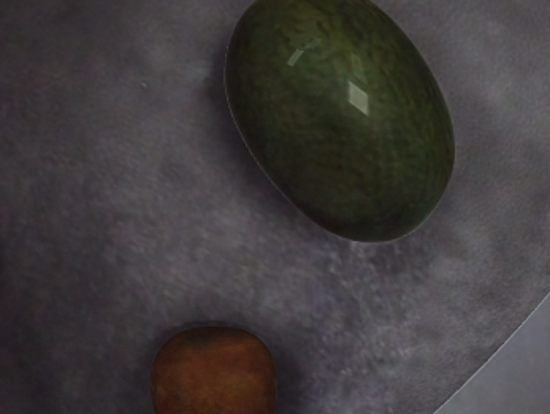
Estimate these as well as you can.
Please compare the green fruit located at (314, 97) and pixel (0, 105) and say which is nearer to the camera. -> The green fruit located at (314, 97).
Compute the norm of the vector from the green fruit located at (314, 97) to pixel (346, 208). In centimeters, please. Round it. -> 3 cm.
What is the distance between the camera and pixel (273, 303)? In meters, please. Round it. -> 0.21 m.
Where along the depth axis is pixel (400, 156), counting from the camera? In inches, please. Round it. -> 5 in.
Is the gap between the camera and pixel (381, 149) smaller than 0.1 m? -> No.
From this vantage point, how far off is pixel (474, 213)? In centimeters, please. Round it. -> 20 cm.
